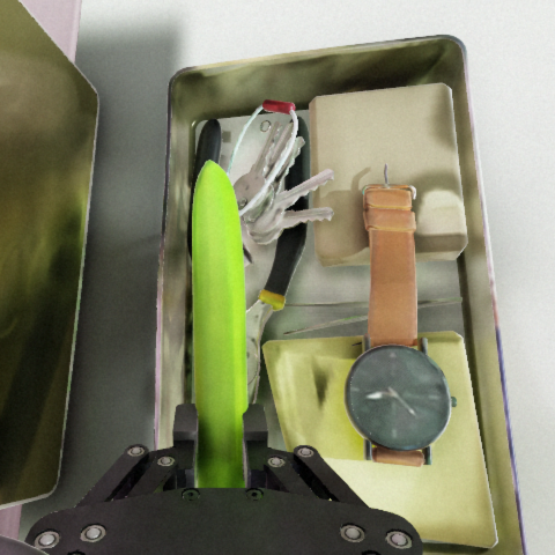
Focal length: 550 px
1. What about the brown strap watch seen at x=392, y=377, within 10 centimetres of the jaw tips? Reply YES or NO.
YES
